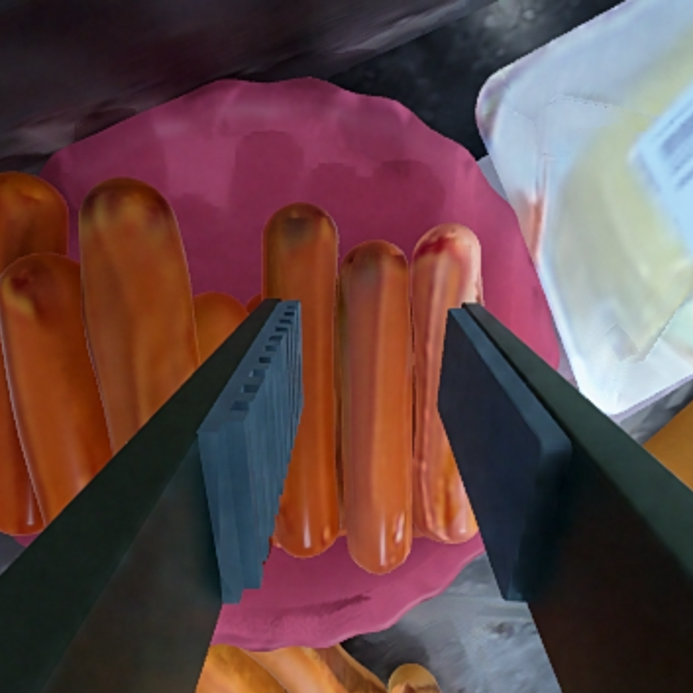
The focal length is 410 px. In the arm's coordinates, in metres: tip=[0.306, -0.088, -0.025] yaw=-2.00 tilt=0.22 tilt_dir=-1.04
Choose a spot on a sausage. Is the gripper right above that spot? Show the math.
Sausage: at (375, 446)
Spot straight below the gripper: (344, 322)
Error right in the picture ≈ 0.010 m
Error up in the picture ≈ -0.039 m
Picture right, in the arm's axes = (cos(yaw), sin(yaw)) = (cos(-2.00), sin(-2.00)) = (-0.416, -0.909)
Picture up, in the arm's axes = (-sin(yaw), cos(yaw)) = (0.909, -0.416)
Move = error right * picture right + error up * picture up = 0.010 * (-0.416, -0.909) + (-0.039) * (0.909, -0.416) = (-0.040, 0.007) m
New position = tip + move = (0.306, -0.088) + (-0.040, 0.007) = (0.266, -0.081) m
Length of the move = sqrt((-0.040)^2 + 0.007^2) = 0.041 m
Lined up (within 0.02 m)? 0.041 >= 0.02, so no
